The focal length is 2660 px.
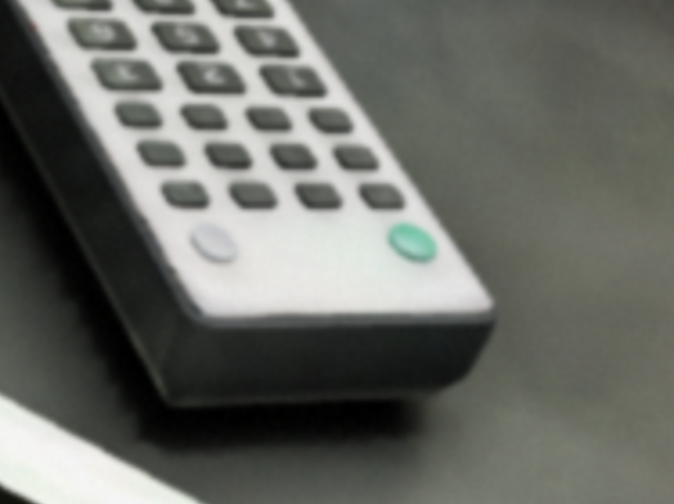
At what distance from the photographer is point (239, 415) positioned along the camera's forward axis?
1.172ft

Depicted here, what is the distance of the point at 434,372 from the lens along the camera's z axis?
362 millimetres

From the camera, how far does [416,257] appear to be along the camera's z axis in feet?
1.19

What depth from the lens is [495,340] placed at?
392mm

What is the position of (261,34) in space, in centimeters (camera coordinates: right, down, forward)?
(-1.1, -3.2, 39.5)

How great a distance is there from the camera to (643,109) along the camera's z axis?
0.46 metres

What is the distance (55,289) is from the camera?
1.199 feet

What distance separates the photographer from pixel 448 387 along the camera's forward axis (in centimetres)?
36.8

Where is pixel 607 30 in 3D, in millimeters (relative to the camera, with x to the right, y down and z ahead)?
(49, -40, 483)

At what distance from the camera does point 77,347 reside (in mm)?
357

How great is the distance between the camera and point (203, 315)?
338 millimetres
